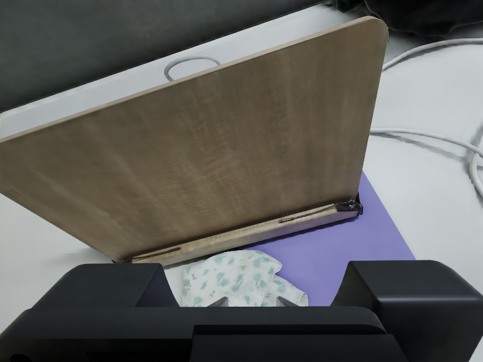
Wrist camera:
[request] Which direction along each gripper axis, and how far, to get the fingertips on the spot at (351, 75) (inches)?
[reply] You'd move 3.5 in to the right, 5.4 in up and 4.6 in forward.
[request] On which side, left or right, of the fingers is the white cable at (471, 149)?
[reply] Looks like right.
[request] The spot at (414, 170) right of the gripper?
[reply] yes
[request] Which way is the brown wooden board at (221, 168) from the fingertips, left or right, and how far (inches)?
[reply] Roughly 1.3 in to the left.
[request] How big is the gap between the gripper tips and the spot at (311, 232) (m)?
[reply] That's about 0.243 m.
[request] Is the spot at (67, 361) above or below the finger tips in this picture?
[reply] In the picture, the spot at (67, 361) is below the finger tips.
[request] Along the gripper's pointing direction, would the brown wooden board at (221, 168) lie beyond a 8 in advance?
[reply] no
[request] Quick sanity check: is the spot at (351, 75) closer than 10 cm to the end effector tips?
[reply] no
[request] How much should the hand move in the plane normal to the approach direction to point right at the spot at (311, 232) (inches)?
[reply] In the end effector's frame, pointing the fingers straight at the spot at (311, 232) calls for a shift of 4.0 in to the right and 3.4 in down.
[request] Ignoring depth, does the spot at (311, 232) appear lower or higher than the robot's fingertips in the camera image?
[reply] In the camera image, the spot at (311, 232) appears higher than the robot's fingertips.
